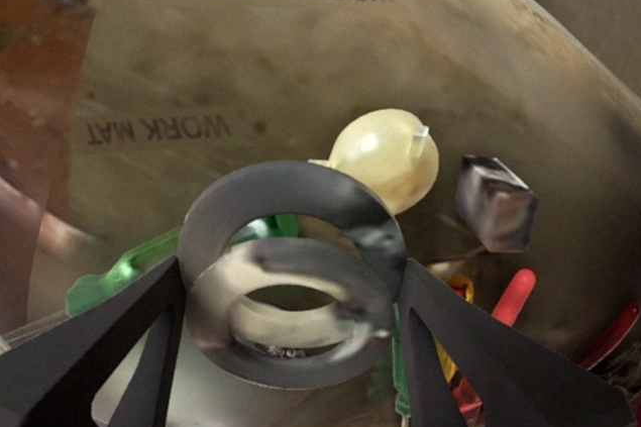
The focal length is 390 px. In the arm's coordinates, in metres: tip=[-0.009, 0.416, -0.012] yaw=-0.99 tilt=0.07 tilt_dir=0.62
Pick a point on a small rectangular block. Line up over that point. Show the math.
Small rectangular block: pixel (502, 210)
Where the gripper would land: (294, 188)
Gap right in the picture ≈ 0.073 m
Gap up in the picture ≈ 0.013 m (as if seen from straight overhead; perspective puts the point's pixel below the landing spot)
Picture right, in the arm's axes = (cos(yaw), sin(yaw)) = (cos(-0.99), sin(-0.99)) = (0.549, -0.836)
Picture up, in the arm's axes = (-sin(yaw), cos(yaw)) = (0.836, 0.549)
Move = gap right × picture right + gap up × picture up = 0.073 × (0.549, -0.836) + 0.013 × (0.836, 0.549) = (0.051, -0.054) m
New position = tip + move = (-0.009, 0.416) + (0.051, -0.054) = (0.042, 0.362) m
Distance to move = √(0.051² + (-0.054)²) = 0.074 m
Lined up already (within 0.02 m)? 0.074 ≥ 0.02, so no
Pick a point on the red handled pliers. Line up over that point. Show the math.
Red handled pliers: pixel (616, 337)
Where the gripper would land: (294, 188)
Gap right in the picture ≈ 0.230 m
Gap up in the picture ≈ -0.103 m
Picture right, in the arm's axes = (cos(yaw), sin(yaw)) = (cos(-0.99), sin(-0.99)) = (0.549, -0.836)
Picture up, in the arm's axes = (-sin(yaw), cos(yaw)) = (0.836, 0.549)
Move = gap right × picture right + gap up × picture up = 0.230 × (0.549, -0.836) + (-0.103) × (0.836, 0.549) = (0.040, -0.249) m
New position = tip + move = (-0.009, 0.416) + (0.040, -0.249) = (0.031, 0.167) m
Distance to move = √(0.040² + (-0.249)²) = 0.252 m
Lined up already (within 0.02 m)? 0.252 ≥ 0.02, so no
